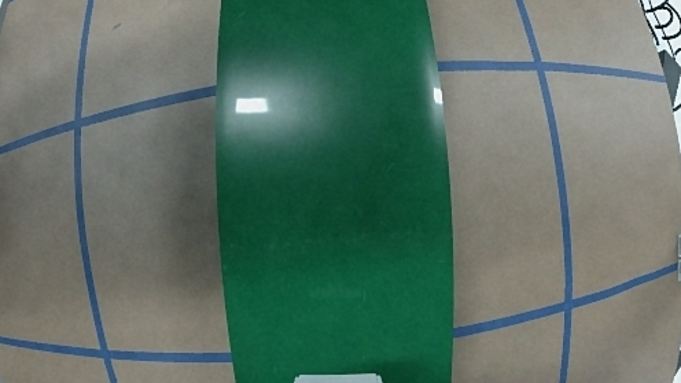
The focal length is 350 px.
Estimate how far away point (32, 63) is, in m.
0.290
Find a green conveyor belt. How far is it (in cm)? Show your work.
Position in the image: (342, 22)
Endpoints: (216, 179), (448, 170)
Apparent size = sqrt((448 - 216)^2 + (179 - 170)^2) = 232 px
True size: about 15.0 cm
Depth = focal length * true size / apparent size = 350 * 15.0 / 232 = 22.6 cm
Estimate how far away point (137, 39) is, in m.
0.291
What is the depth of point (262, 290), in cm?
21.8
